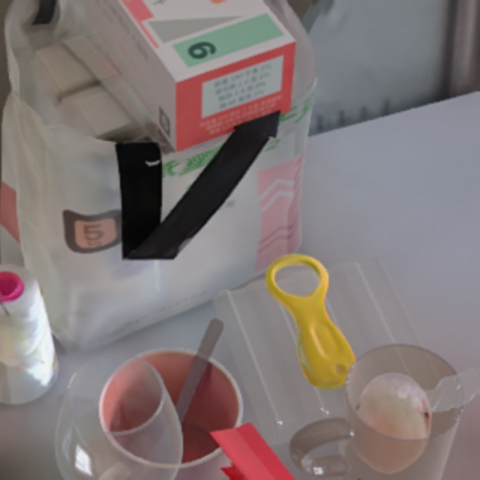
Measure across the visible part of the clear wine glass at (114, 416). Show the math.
Actual size ~ 7.2 cm
Endpoints: (58, 416), (178, 416)
Size in pixels = 178 - 58 = 120 px
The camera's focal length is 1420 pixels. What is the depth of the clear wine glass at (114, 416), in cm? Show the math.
Distance from the camera = focal length * actual size / size in pixels = 1420 * 7.2 / 120 = 85.2 cm
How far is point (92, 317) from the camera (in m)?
1.086
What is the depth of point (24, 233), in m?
1.089
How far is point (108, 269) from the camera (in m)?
1.041
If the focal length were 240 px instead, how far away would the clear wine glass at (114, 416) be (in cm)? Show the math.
Distance from the camera = focal length * actual size / size in pixels = 240 * 7.2 / 120 = 14.4 cm
